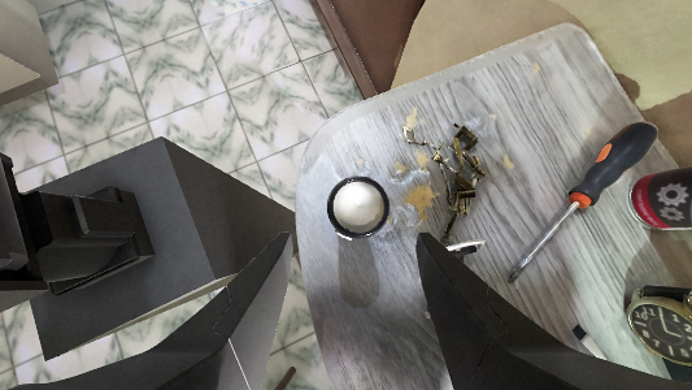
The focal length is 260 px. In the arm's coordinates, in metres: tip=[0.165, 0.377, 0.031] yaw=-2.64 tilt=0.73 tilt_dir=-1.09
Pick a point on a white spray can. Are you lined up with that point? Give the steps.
White spray can: at (688, 190)
Where the gripper would land, going straight down: (347, 239)
Gap right in the image ~ 0.253 m
Gap up in the image ~ 0.037 m
Image right, in the arm's axes = (cos(yaw), sin(yaw)) = (cos(-2.64), sin(-2.64)) = (-0.877, -0.481)
Image up, in the arm's axes = (-sin(yaw), cos(yaw)) = (0.481, -0.877)
Move = gap right * image right + gap up * image up = 0.253 * (-0.877, -0.481) + 0.037 * (0.481, -0.877) = (-0.204, -0.154) m
New position = tip + move = (0.165, 0.377) + (-0.204, -0.154) = (-0.039, 0.223) m
Length of the move = sqrt((-0.204)**2 + (-0.154)**2) = 0.256 m
Lined up (within 0.02 m)? 0.256 >= 0.02, so no
